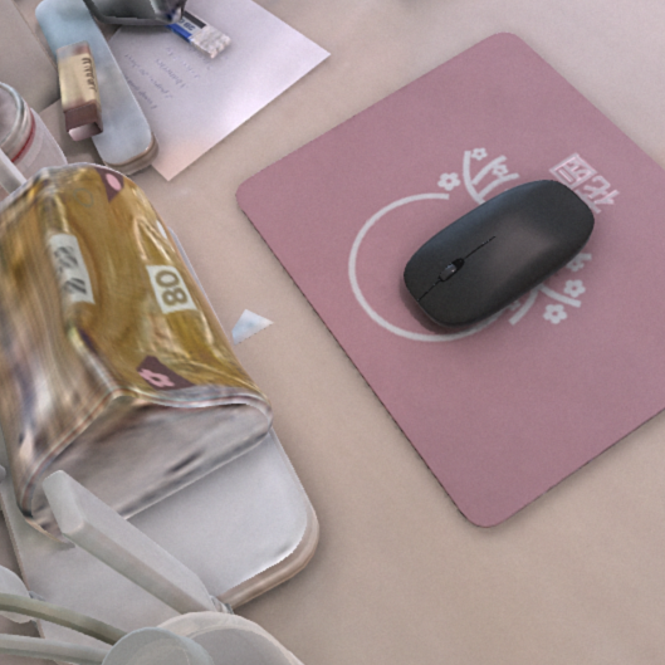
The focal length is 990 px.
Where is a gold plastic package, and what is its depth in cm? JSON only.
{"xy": [128, 425], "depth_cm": 43.4}
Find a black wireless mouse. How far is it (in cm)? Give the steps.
Position in the image: (517, 221)
Edges: (418, 305), (579, 198)
Size in the image = √((579 − 418)² + (305 − 198)²) = 193 px
Actual size ≈ 10.9 cm
Depth = focal length × actual size ÷ size in the image = 990 × 10.9 ÷ 193 = 55.9 cm
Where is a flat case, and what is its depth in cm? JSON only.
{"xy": [125, 128], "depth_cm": 64.0}
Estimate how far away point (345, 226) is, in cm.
58.5
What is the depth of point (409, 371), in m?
0.529
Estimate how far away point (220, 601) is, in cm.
46.0
